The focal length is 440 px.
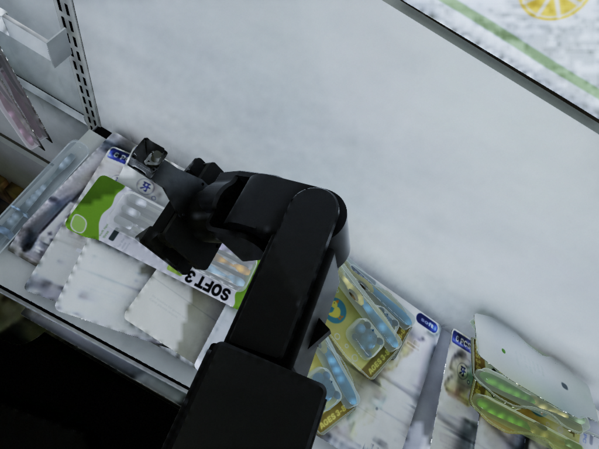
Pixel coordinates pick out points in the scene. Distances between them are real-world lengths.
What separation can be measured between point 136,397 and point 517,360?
1309 millimetres

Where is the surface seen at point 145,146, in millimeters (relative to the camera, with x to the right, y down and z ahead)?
(-142, -72, 407)

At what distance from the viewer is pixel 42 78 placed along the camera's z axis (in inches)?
26.75

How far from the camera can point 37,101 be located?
0.752 meters

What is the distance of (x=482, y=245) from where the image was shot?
1.670 feet

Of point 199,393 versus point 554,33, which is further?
point 554,33

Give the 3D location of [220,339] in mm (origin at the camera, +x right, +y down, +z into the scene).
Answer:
(-98, 143, 549)

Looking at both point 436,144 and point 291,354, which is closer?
point 291,354

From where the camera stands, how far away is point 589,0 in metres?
0.277

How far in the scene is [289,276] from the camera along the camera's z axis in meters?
0.338

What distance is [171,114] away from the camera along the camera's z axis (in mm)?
592

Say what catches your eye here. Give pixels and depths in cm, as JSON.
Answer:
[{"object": "slim translucent case", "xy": [48, 176], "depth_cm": 63.2}]

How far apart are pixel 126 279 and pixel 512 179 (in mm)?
448

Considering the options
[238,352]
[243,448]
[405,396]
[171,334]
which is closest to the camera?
[243,448]

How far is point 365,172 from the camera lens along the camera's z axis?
0.503 m

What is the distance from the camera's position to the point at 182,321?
55.2 cm

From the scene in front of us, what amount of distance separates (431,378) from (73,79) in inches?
27.14

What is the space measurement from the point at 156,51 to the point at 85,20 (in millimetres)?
100
